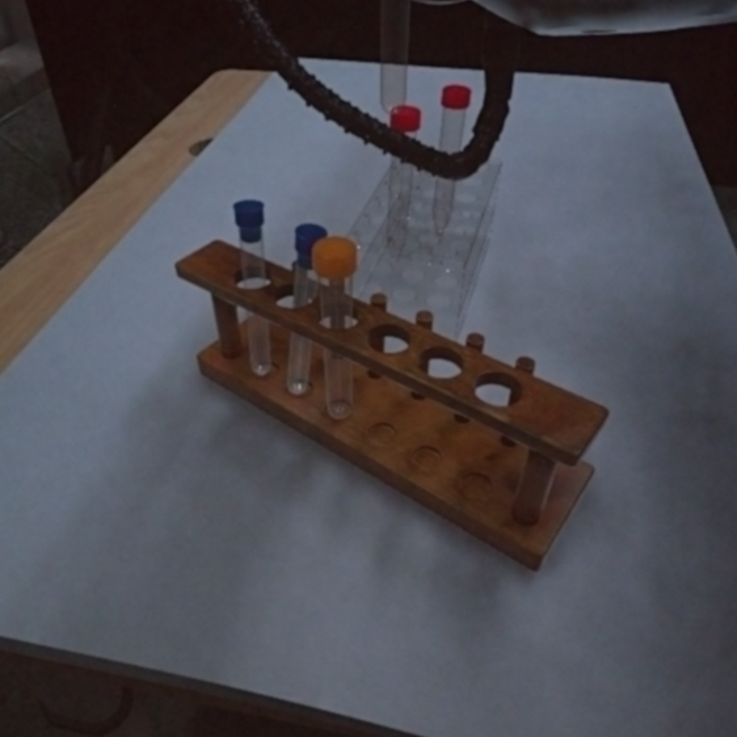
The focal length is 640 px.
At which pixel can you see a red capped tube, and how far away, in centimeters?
(449, 116), 45.7 centimeters

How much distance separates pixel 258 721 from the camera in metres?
0.817

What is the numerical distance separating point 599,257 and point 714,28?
3.995 ft

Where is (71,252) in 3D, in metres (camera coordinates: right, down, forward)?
(-0.259, -0.101, 0.555)

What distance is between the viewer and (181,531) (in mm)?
330

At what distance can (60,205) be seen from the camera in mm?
1769

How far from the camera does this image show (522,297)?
48.3 cm

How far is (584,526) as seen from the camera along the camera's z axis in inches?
13.29

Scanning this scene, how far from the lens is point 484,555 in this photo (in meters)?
0.324

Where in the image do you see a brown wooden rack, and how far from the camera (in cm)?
(454, 467), 34.3 cm

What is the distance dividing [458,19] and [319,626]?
1.544m

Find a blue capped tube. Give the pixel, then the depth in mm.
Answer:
(297, 358), 360 mm

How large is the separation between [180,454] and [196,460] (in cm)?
1.1

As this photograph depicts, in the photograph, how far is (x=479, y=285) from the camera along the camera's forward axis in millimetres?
494

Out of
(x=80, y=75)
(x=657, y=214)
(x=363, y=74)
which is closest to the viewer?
(x=657, y=214)

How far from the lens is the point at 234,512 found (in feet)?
1.114

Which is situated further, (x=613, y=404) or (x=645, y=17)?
(x=613, y=404)

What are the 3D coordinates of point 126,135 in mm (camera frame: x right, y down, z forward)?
(-659, -633, 1729)

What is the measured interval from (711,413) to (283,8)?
1562 mm

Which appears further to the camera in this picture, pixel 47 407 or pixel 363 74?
pixel 363 74
